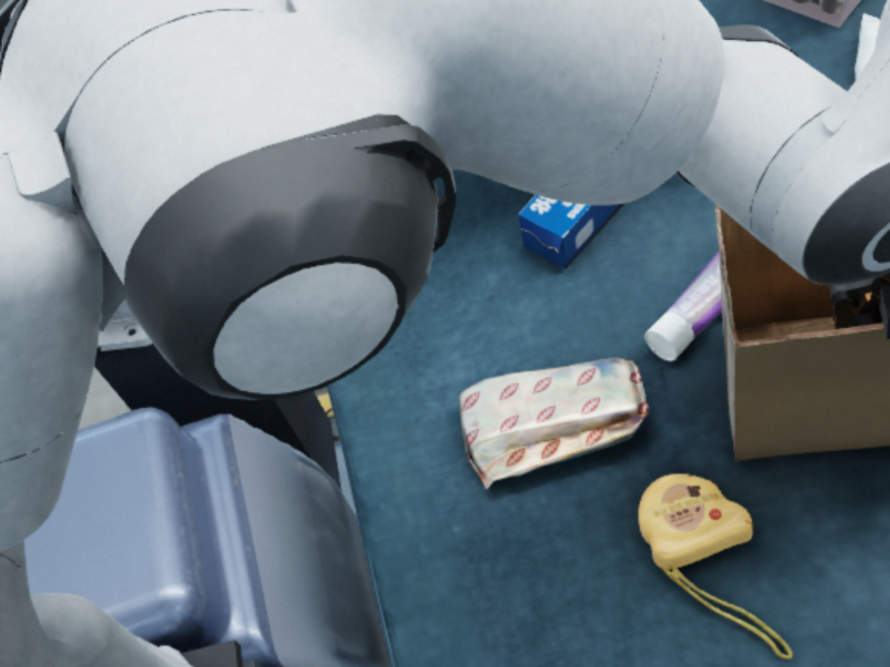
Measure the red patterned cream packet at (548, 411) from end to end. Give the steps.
Physical span ~ 15.5 cm
Edges: (463, 441), (641, 380)
Span in the image = sqrt((641 - 463)**2 + (441 - 380)**2) = 188 px
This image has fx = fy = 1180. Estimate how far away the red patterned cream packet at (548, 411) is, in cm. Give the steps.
Distance = focal length * physical span / span in the image = 1180 * 15.5 / 188 = 97.3 cm
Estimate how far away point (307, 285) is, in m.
0.381
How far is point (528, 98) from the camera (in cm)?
43.5
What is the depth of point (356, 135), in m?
0.389
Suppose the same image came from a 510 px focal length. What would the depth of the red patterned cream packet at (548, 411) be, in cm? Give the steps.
Distance = focal length * physical span / span in the image = 510 * 15.5 / 188 = 42.0 cm
